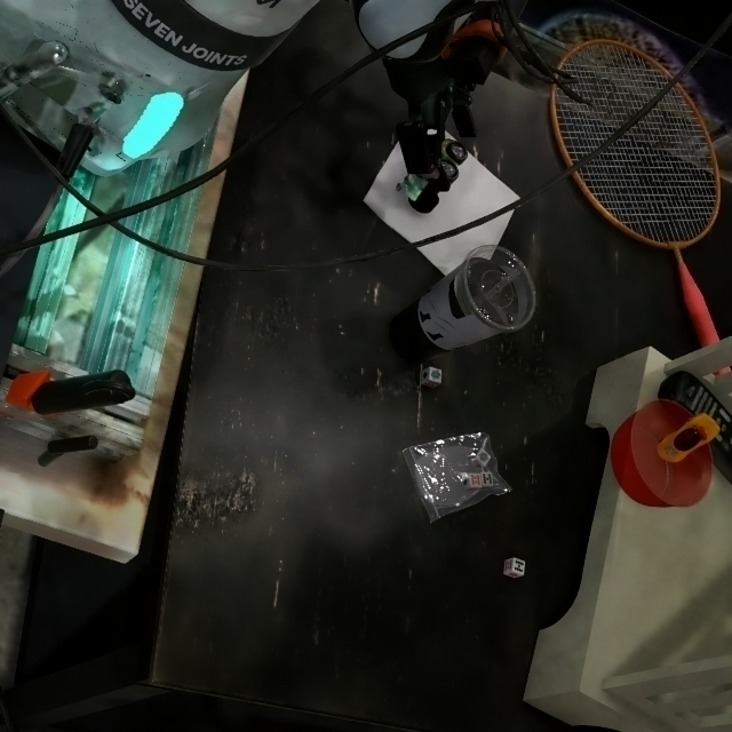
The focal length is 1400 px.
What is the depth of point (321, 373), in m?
1.420
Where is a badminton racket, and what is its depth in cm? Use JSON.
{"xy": [689, 291], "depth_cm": 175.2}
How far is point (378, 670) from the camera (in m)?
1.348
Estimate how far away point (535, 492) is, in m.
1.531
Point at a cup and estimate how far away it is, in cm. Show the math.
Location: (448, 326)
Endpoints: (421, 295), (451, 351)
Size in pixels = sqrt((451 - 421)^2 + (351 - 295)^2) = 64 px
Actual size ≈ 6.5 cm
Distance from the camera = focal length * actual size / size in pixels = 1400 * 6.5 / 64 = 142.2 cm
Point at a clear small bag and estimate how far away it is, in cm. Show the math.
Location: (463, 474)
Endpoints: (443, 439), (470, 505)
Size in pixels = sqrt((470 - 443)^2 + (505 - 439)^2) = 71 px
Actual size ≈ 7.4 cm
Distance from the camera = focal length * actual size / size in pixels = 1400 * 7.4 / 71 = 145.9 cm
